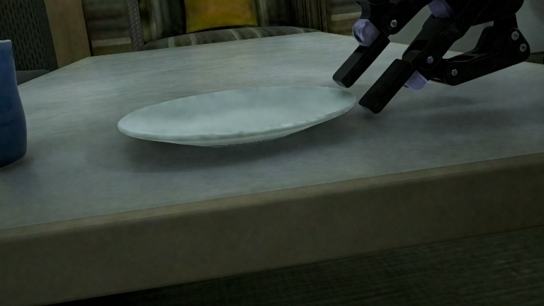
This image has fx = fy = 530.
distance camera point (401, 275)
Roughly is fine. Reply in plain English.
In this image, the depth of point (401, 275) is roughly 40 inches.
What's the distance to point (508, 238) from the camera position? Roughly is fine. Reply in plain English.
As far as I can tell, point (508, 238) is 44 inches from the camera.
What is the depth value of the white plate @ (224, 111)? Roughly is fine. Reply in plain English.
As far as I can tell, the white plate @ (224, 111) is 14 inches from the camera.
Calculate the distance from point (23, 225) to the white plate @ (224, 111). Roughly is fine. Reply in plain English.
Point (23, 225) and the white plate @ (224, 111) sit about 7 inches from each other.
